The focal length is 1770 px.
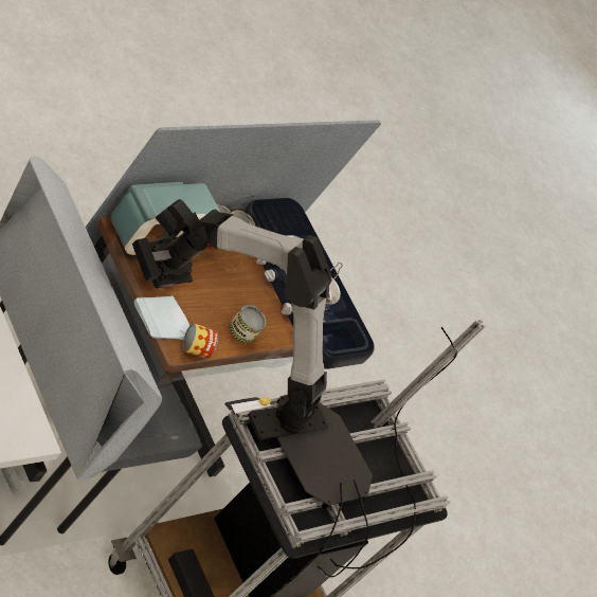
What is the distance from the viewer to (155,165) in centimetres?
396.2

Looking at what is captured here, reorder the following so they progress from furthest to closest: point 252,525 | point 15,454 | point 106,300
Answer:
point 252,525 → point 106,300 → point 15,454

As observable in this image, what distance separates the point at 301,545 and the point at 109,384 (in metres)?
0.542

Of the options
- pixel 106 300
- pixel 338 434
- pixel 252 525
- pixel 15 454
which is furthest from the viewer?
pixel 252 525

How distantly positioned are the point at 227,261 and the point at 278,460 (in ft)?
1.689

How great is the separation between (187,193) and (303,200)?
1.647ft

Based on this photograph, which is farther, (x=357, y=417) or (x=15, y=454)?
(x=357, y=417)

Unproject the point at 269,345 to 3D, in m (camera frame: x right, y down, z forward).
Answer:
(-0.067, 0.109, 4.090)

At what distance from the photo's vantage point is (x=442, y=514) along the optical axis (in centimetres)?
413.0

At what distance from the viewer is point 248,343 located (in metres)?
4.058

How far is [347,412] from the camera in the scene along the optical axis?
13.651ft

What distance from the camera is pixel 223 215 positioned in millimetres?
3813

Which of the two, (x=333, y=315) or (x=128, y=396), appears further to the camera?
(x=333, y=315)

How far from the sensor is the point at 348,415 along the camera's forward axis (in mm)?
4156

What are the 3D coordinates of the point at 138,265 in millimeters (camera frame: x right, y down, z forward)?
(-364, -76, 4018)

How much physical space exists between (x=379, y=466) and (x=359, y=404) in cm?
16.6

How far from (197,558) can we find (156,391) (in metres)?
0.681

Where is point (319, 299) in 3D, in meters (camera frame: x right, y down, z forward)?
(0.044, 0.001, 3.772)

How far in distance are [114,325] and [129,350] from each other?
0.206 ft

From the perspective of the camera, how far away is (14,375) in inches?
142.08

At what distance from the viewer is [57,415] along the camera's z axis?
156.01 inches

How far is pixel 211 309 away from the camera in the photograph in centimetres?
405.8
